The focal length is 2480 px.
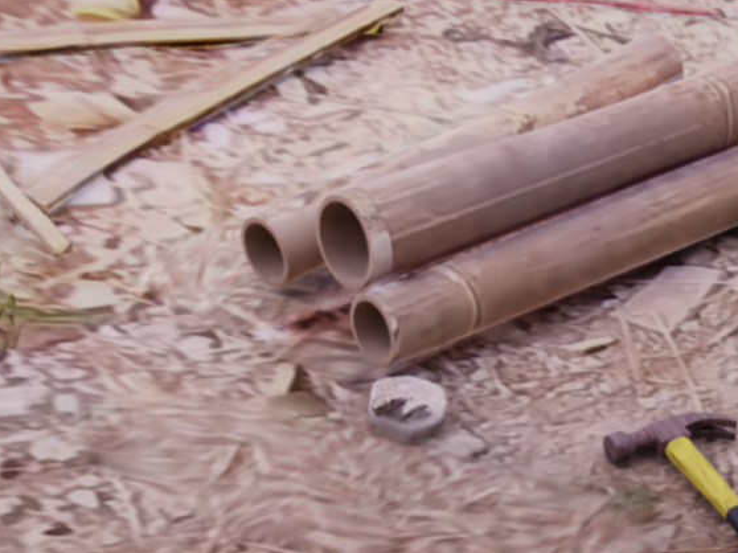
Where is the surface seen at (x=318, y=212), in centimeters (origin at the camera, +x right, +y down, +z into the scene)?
(-4.3, -5.5, 211.2)

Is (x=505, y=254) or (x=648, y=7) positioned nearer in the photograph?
(x=505, y=254)

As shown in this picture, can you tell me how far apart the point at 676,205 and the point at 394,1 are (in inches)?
20.96

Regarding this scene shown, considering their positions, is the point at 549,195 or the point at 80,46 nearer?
the point at 549,195

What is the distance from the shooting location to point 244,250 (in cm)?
222.5

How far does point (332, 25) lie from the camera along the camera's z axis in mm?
2609

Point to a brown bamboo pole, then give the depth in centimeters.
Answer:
[474,211], 211.9 centimeters

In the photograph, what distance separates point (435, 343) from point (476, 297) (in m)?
0.053

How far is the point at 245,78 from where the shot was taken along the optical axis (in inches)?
99.75

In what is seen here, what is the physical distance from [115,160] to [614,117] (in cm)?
50.1

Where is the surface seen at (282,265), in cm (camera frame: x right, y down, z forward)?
(-7.8, -1.0, 223.0)

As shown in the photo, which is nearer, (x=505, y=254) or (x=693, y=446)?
(x=693, y=446)

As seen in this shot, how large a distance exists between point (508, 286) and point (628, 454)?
0.200 m

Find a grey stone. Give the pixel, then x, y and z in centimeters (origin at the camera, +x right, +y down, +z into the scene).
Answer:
(408,417), at (3.2, 11.6, 204.5)

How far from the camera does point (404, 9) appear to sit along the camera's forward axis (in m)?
2.637

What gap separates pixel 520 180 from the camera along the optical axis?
2.148 metres

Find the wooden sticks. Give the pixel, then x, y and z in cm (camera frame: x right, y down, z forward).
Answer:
(42, 193), at (-30.8, -7.8, 234.8)

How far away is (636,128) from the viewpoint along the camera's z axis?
2.231 meters

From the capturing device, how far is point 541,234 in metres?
2.161

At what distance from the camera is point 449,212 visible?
2.103m
